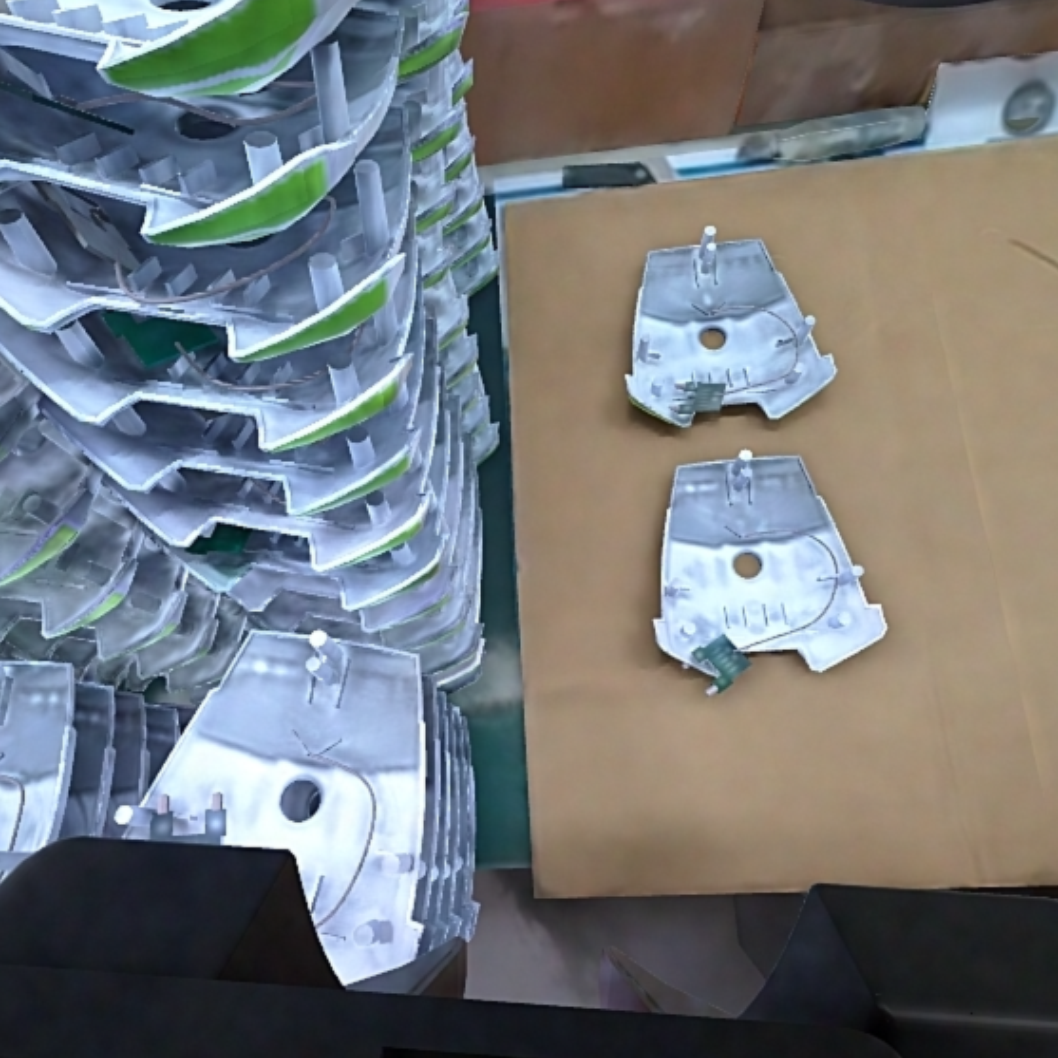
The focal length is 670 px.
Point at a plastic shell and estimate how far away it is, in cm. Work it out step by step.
Location: (732, 523)
Edges: (731, 459), (775, 649)
Apparent size = √((775 - 731)² + (649 - 459)²) = 195 px
Real size ≈ 9.9 cm
Depth = focal length · real size / apparent size = 670 · 9.9 / 195 = 34.0 cm
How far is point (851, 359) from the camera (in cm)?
36.5
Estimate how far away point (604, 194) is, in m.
0.405
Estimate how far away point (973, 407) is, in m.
0.352
